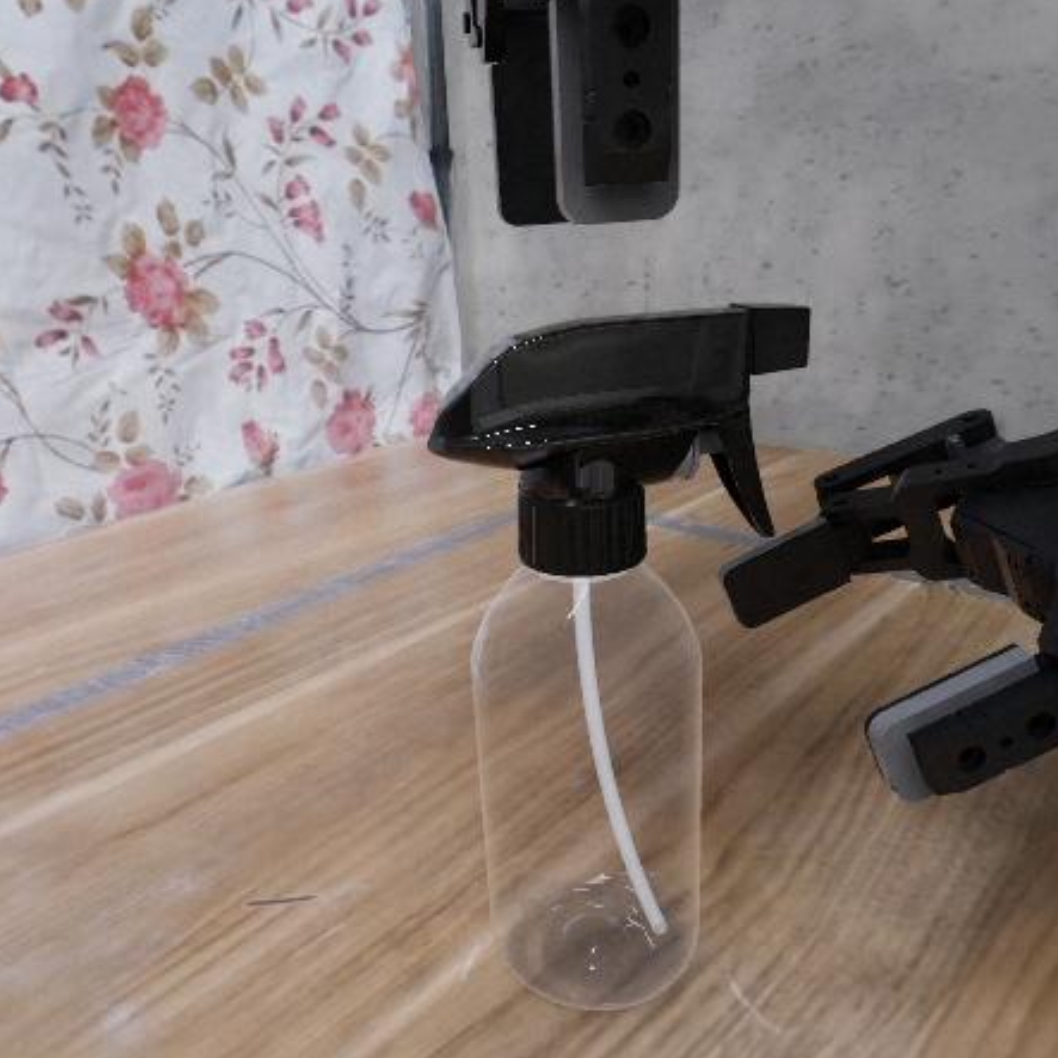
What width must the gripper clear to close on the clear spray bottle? 5.6 cm.
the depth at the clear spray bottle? 20.9 cm.
